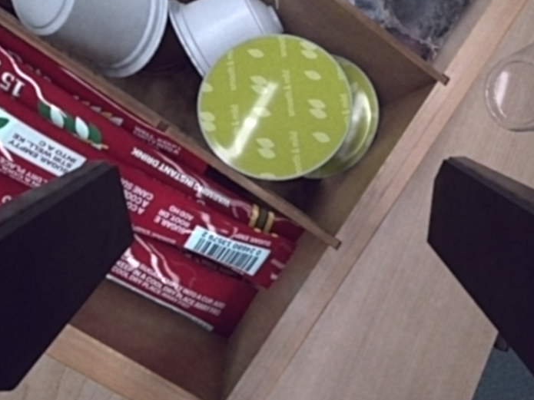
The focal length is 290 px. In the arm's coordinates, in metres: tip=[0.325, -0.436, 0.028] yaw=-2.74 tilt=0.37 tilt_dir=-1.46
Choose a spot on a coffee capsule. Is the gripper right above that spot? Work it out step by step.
Coffee capsule: at (266, 135)
Where the gripper would land: (263, 185)
Error right in the image ≈ -0.002 m
Error up in the image ≈ 0.020 m
Image right, in the arm's axes = (cos(yaw), sin(yaw)) = (cos(-2.74), sin(-2.74)) = (-0.920, -0.391)
Image up, in the arm's axes = (-sin(yaw), cos(yaw)) = (0.391, -0.920)
Move = error right × image right + error up × image up = -0.002 × (-0.920, -0.391) + 0.020 × (0.391, -0.920) = (0.010, -0.018) m
Target = tip + move = (0.325, -0.436) + (0.010, -0.018) = (0.335, -0.454) m
Distance to move = √(0.010² + (-0.018)²) = 0.021 m
Lined up (within 0.02 m)? 0.021 ≥ 0.02, so no
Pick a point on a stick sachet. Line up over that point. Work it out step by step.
Stick sachet: at (18, 133)
Where the gripper would land: (263, 185)
Error right in the image ≈ -0.083 m
Error up in the image ≈ 0.021 m
Image right, in the arm's axes = (cos(yaw), sin(yaw)) = (cos(-2.74), sin(-2.74)) = (-0.920, -0.391)
Image up, in the arm's axes = (-sin(yaw), cos(yaw)) = (0.391, -0.920)
Move = error right × image right + error up × image up = -0.083 × (-0.920, -0.391) + 0.021 × (0.391, -0.920) = (0.085, 0.013) m
Target = tip + move = (0.325, -0.436) + (0.085, 0.013) = (0.410, -0.423) m
Distance to move = √(0.085² + 0.013²) = 0.086 m
Lined up to begin with (within 0.02 m)? 0.086 ≥ 0.02, so no
